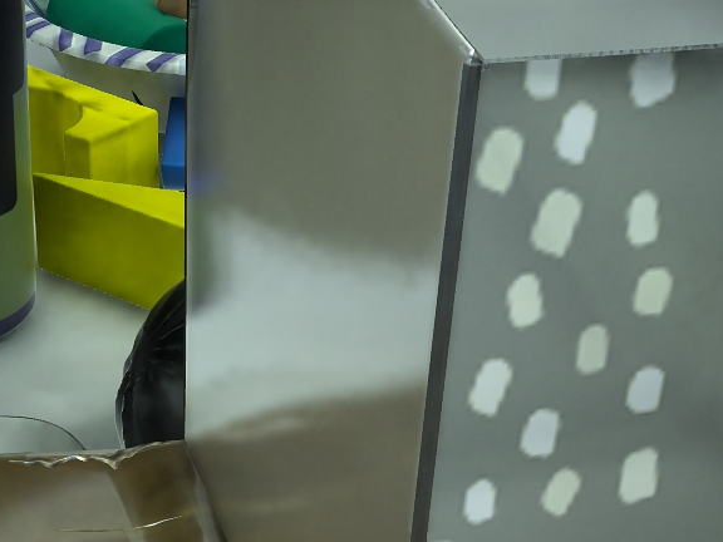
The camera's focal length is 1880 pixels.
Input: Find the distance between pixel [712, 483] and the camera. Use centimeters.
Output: 23.0 cm
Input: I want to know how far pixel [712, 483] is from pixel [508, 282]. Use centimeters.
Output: 4.6 cm
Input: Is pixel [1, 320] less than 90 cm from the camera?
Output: yes
